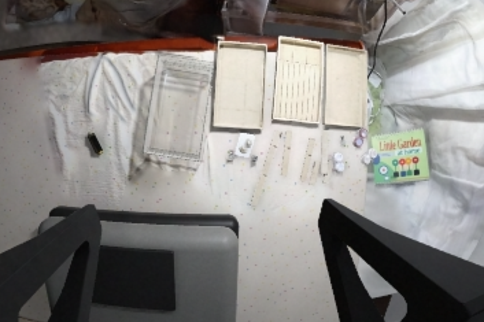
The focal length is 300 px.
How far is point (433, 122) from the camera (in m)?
0.749
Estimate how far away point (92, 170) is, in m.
0.772
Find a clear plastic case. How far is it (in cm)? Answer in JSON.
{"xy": [184, 122], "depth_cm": 71.0}
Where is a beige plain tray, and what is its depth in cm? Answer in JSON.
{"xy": [247, 97], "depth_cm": 79.1}
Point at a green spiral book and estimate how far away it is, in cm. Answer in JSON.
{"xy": [410, 165], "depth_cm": 82.0}
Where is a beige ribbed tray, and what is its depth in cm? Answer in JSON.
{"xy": [305, 102], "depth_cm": 78.9}
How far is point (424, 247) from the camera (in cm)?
6.4
